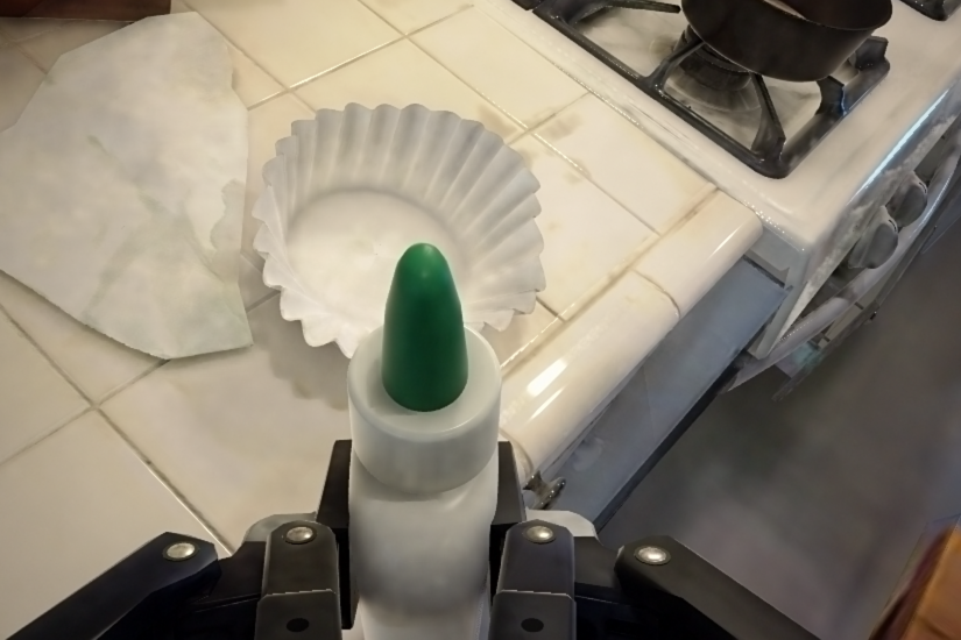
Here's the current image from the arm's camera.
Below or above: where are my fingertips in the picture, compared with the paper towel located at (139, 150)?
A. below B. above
A
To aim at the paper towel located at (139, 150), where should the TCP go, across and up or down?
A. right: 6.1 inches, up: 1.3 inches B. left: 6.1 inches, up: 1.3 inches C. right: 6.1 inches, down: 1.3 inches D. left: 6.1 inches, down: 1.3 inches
B
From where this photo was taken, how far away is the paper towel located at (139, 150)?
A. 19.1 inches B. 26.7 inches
A
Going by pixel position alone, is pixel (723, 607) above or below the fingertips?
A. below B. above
A
